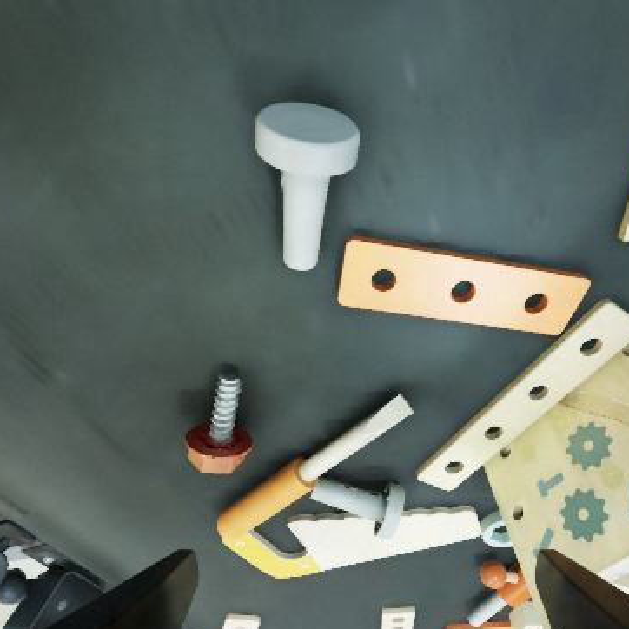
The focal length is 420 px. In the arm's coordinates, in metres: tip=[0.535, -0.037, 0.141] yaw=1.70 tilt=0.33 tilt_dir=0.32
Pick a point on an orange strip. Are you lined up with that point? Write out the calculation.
Orange strip: at (489, 301)
Where the gripper would land: (353, 318)
Gap right in the picture ≈ 0.062 m
Gap up in the picture ≈ 0.011 m
Picture right, in the arm's axes = (cos(yaw), sin(yaw)) = (cos(1.70), sin(1.70)) = (-0.129, 0.992)
Picture up, in the arm's axes = (-sin(yaw), cos(yaw)) = (-0.992, -0.129)
Move = gap right · picture right + gap up · picture up = 0.062 · (-0.129, 0.992) + 0.011 · (-0.992, -0.129) = (-0.019, 0.060) m
New position = tip + move = (0.535, -0.037) + (-0.019, 0.060) = (0.516, 0.023) m
Distance to move = √((-0.019)² + 0.060²) = 0.063 m
Lined up (within 0.02 m)? 0.063 ≥ 0.02, so no
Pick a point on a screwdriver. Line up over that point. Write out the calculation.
Screwdriver: at (263, 506)
Where the gripper would land: (353, 318)
Gap right in the picture ≈ -0.058 m
Gap up in the picture ≈ -0.118 m
Picture right, in the arm's axes = (cos(yaw), sin(yaw)) = (cos(1.70), sin(1.70)) = (-0.129, 0.992)
Picture up, in the arm's axes = (-sin(yaw), cos(yaw)) = (-0.992, -0.129)
Move = gap right · picture right + gap up · picture up = -0.058 · (-0.129, 0.992) + (-0.118) · (-0.992, -0.129) = (0.125, -0.042) m
New position = tip + move = (0.535, -0.037) + (0.125, -0.042) = (0.660, -0.079) m
Distance to move = √(0.125² + (-0.042)²) = 0.132 m
Already lined up (within 0.02 m)? 0.132 ≥ 0.02, so no
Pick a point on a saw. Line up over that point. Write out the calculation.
Saw: at (353, 542)
Where the gripper would land: (353, 318)
Gap right in the picture ≈ -0.005 m
Gap up in the picture ≈ -0.189 m
Picture right, in the arm's axes = (cos(yaw), sin(yaw)) = (cos(1.70), sin(1.70)) = (-0.129, 0.992)
Picture up, in the arm's axes = (-sin(yaw), cos(yaw)) = (-0.992, -0.129)
Move = gap right · picture right + gap up · picture up = -0.005 · (-0.129, 0.992) + (-0.189) · (-0.992, -0.129) = (0.188, 0.019) m
New position = tip + move = (0.535, -0.037) + (0.188, 0.019) = (0.723, -0.018) m
Distance to move = √(0.188² + 0.019²) = 0.189 m
Already lined up (within 0.02 m)? 0.189 ≥ 0.02, so no
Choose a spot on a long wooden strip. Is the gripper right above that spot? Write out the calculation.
Long wooden strip: at (504, 412)
Where the gripper would land: (353, 318)
Gap right in the picture ≈ 0.083 m
Gap up in the picture ≈ -0.062 m
Picture right, in the arm's axes = (cos(yaw), sin(yaw)) = (cos(1.70), sin(1.70)) = (-0.129, 0.992)
Picture up, in the arm's axes = (-sin(yaw), cos(yaw)) = (-0.992, -0.129)
Move = gap right · picture right + gap up · picture up = 0.083 · (-0.129, 0.992) + (-0.062) · (-0.992, -0.129) = (0.051, 0.090) m
New position = tip + move = (0.535, -0.037) + (0.051, 0.090) = (0.586, 0.053) m
Distance to move = √(0.051² + 0.090²) = 0.103 m
Lined up (within 0.02 m)? 0.103 ≥ 0.02, so no
